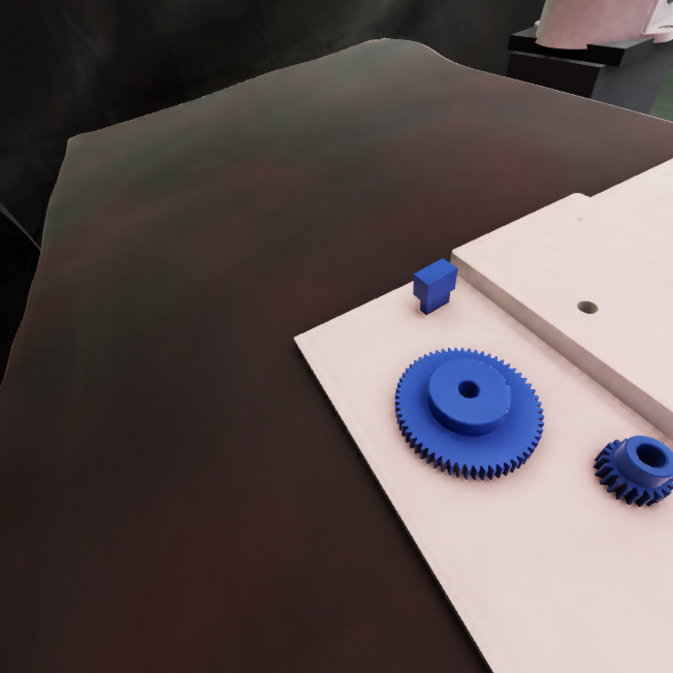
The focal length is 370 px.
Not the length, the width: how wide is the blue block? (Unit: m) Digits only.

0.025

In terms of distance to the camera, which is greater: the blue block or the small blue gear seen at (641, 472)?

blue block

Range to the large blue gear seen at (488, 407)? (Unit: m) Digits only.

0.154

